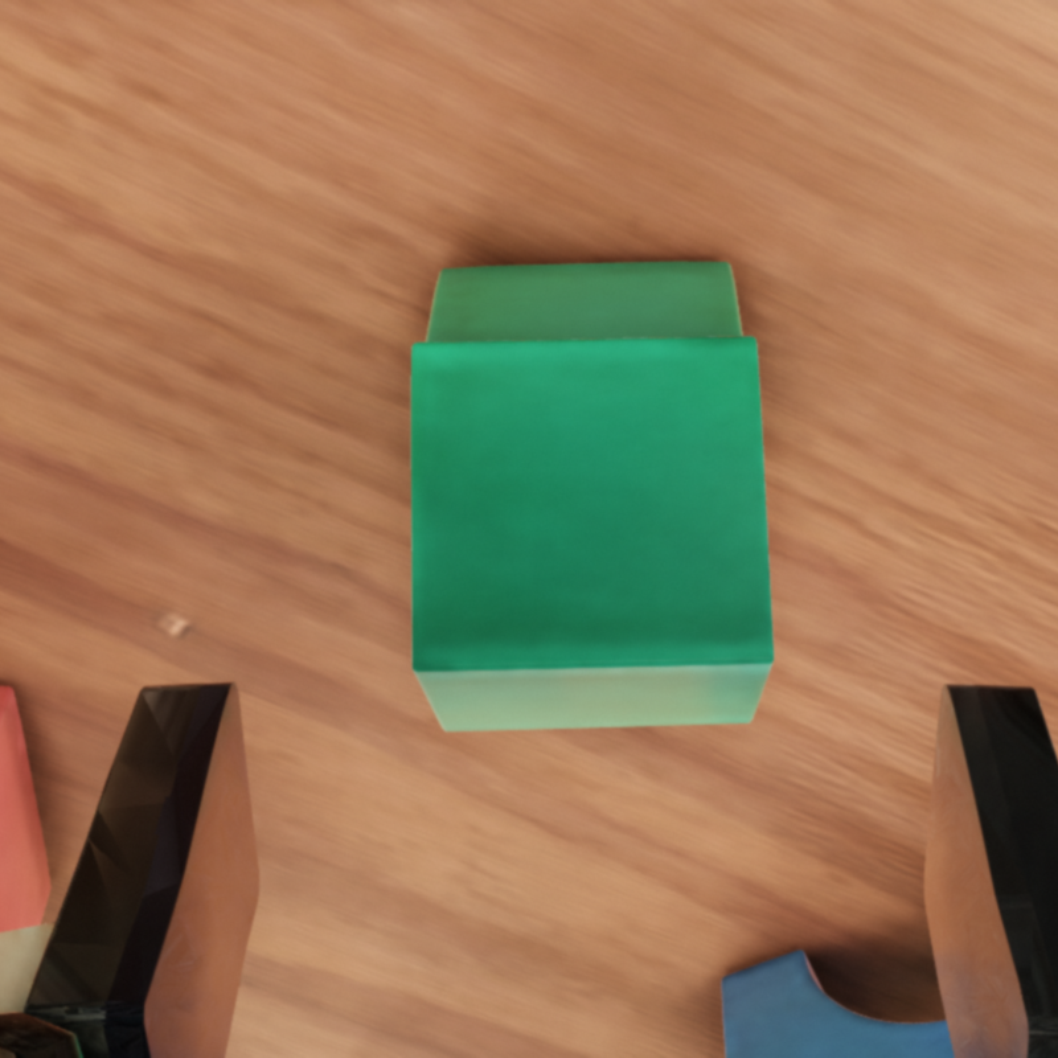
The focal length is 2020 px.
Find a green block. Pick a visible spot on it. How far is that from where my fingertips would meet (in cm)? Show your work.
Where the fingertips would meet: at (590, 754), depth ~ 16.1 cm
Green block: at (624, 488), depth ~ 16.6 cm
Forward = object depth - fingertip depth = 16.6 - 16.1 = 0.5 cm
Right of the fingertips ~ 0.3 cm
Down from the fingertips ~ -2.1 cm
Distance = sqrt(forward**2 + right**2 + down**2) = sqrt(0.5**2 + 0.3**2 + (-2.1)**2) = 2.2 cm
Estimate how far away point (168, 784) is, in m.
0.141
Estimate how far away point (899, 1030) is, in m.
0.226
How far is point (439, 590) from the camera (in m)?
0.164
